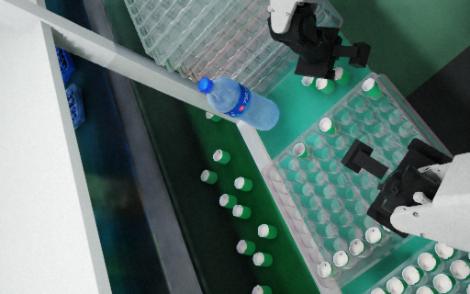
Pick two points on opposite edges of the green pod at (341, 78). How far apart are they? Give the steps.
True span ≈ 3.9 cm
Endpoints: (341, 67), (342, 85)
Apparent span = √((342 − 341)² + (85 − 67)²) = 18 px
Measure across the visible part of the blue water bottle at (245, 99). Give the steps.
True span ≈ 7.0 cm
Endpoints: (236, 118), (250, 90)
Apparent span = √((250 − 236)² + (118 − 90)²) = 31 px
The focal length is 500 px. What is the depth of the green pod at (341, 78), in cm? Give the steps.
Distance from the camera = focal length × true span ÷ apparent span = 500 × 3.9 ÷ 18 = 108.3 cm
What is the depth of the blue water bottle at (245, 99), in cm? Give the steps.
Distance from the camera = focal length × true span ÷ apparent span = 500 × 7.0 ÷ 31 = 112.9 cm
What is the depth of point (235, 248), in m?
1.188
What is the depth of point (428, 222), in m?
0.545
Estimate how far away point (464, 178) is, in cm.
52.7
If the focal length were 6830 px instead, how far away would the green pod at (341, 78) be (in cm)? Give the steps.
Distance from the camera = focal length × true span ÷ apparent span = 6830 × 3.9 ÷ 18 = 1479.8 cm
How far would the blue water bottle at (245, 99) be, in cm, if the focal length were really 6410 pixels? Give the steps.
Distance from the camera = focal length × true span ÷ apparent span = 6410 × 7.0 ÷ 31 = 1447.4 cm
